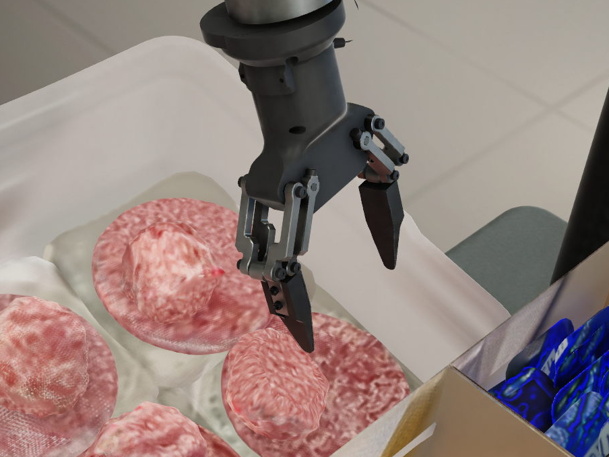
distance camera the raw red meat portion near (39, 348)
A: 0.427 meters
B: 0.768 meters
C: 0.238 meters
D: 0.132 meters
B
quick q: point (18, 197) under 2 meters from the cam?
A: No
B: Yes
B
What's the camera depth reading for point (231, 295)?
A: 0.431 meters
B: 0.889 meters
B
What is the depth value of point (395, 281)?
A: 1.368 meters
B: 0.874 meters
B
